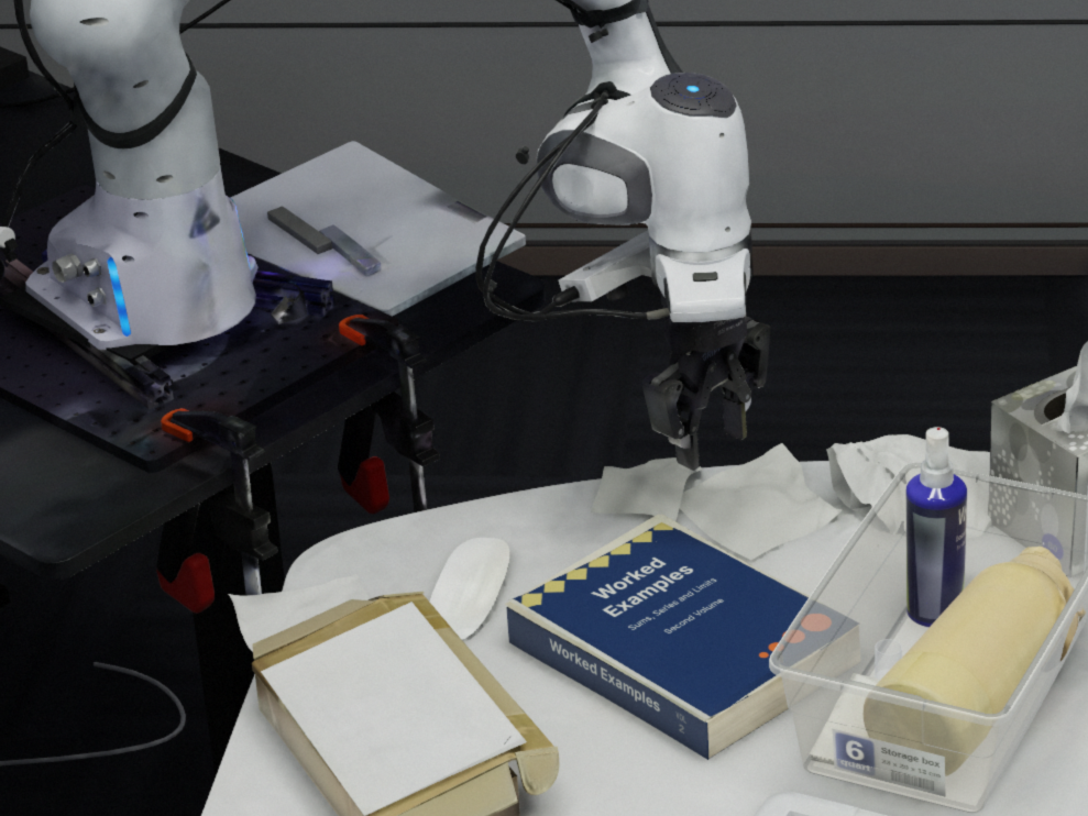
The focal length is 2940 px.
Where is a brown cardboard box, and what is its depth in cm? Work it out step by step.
Pixel: (491, 783)
Endpoints: (314, 785), (480, 661)
Size in pixels = sqrt((480 - 314)^2 + (785 - 661)^2) = 207 px
Real size: about 16.9 cm
Distance from the camera = focal length * real size / size in pixels = 2940 * 16.9 / 207 = 240.0 cm
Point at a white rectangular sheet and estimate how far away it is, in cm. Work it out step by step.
Pixel: (367, 728)
Endpoints: (322, 757), (459, 659)
Size in pixels = sqrt((459 - 322)^2 + (757 - 659)^2) = 168 px
Real size: about 14.2 cm
Distance from the camera = focal length * real size / size in pixels = 2940 * 14.2 / 168 = 248.5 cm
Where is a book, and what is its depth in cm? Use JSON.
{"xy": [639, 619], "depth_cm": 248.1}
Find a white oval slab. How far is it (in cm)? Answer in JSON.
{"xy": [482, 565], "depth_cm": 263.2}
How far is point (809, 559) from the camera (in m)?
2.63
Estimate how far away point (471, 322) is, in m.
2.73
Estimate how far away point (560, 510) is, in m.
2.71
